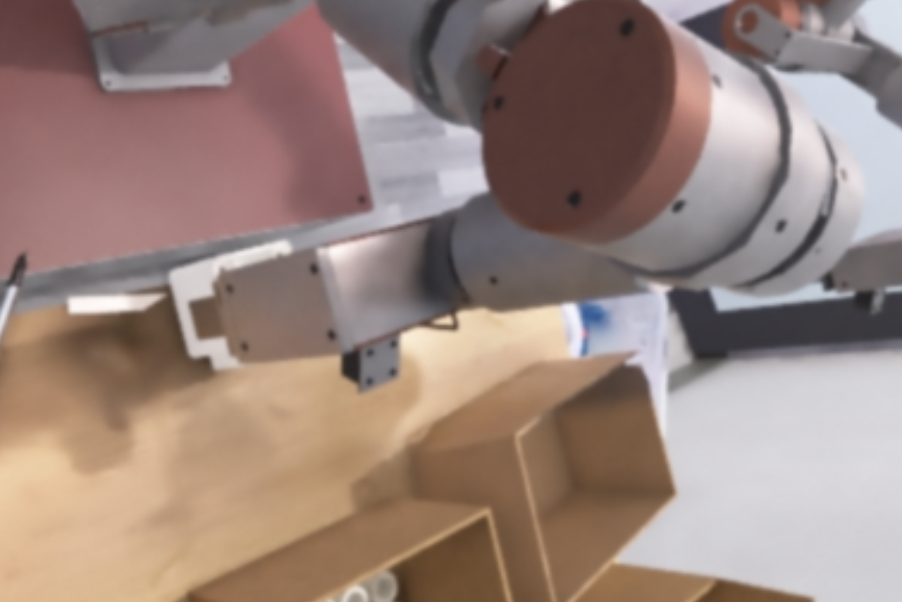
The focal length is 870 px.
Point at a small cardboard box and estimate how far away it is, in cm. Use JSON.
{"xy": [592, 426], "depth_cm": 70.8}
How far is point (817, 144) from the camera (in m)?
0.240
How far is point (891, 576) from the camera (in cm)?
92.0
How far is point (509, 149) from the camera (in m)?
0.241
